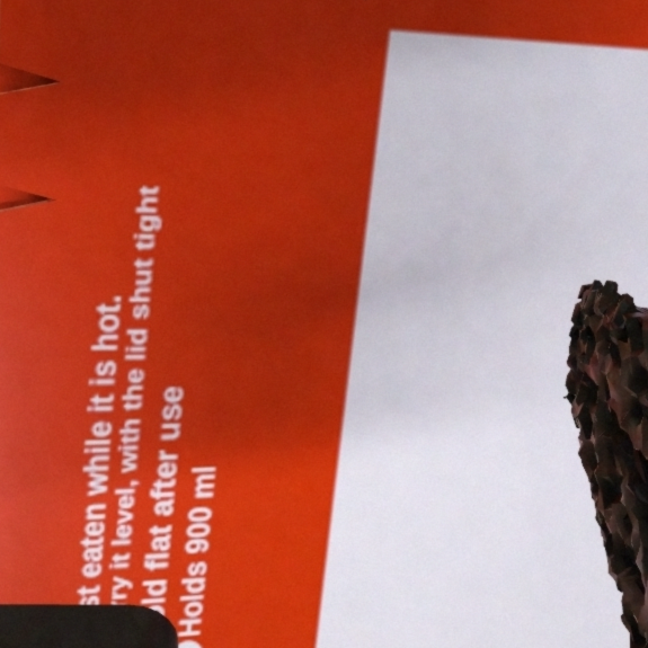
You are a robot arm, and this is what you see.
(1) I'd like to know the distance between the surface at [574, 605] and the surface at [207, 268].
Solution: 12.1 cm
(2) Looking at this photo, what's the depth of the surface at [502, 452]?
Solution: 26.7 cm
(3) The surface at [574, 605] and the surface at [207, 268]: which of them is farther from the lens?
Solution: The surface at [574, 605]
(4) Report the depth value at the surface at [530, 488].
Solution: 27.2 cm
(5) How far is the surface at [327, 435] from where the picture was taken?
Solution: 25.0 cm
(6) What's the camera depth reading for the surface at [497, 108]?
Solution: 24.1 cm
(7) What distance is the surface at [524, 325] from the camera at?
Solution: 25.9 cm
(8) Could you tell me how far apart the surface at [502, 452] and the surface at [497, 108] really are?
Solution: 7.4 cm
